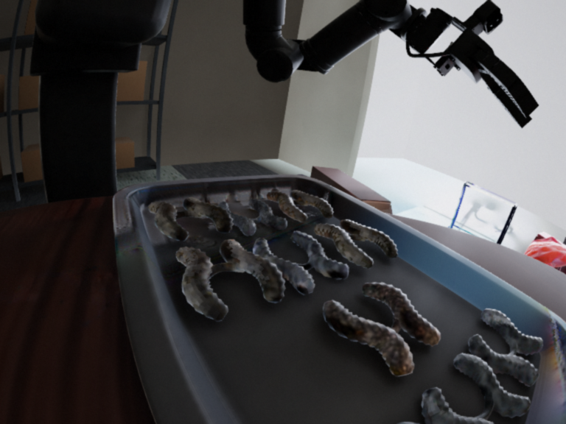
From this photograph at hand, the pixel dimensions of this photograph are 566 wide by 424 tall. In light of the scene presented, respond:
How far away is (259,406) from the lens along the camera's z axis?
0.072 m

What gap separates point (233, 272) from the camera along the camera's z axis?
14.0 cm

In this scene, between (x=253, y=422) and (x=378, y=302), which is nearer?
(x=253, y=422)

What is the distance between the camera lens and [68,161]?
34.9 centimetres

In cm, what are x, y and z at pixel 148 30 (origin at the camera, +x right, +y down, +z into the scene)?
(-16.6, -22.4, 24.3)

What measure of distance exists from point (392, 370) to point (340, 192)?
0.186 meters

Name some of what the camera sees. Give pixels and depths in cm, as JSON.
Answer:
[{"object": "bumpy h-shaped ornament", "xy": [346, 241], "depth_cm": 16.3}, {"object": "spotted h-shaped ornament", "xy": [314, 251], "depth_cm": 16.2}]

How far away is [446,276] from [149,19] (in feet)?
1.300

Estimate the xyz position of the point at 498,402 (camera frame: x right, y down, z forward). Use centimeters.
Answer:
(9.1, 8.1, 6.4)

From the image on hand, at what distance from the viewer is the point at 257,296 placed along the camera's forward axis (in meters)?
0.125

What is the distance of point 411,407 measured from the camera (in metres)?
0.073

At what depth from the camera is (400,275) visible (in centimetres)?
15.9

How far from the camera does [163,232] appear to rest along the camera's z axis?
0.497ft

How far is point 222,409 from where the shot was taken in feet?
0.214

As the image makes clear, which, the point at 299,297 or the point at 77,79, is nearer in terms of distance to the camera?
the point at 299,297

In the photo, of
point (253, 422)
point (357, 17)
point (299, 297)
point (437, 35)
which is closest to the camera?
point (253, 422)

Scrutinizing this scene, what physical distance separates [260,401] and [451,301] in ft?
0.428

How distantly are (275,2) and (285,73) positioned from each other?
5.91 inches
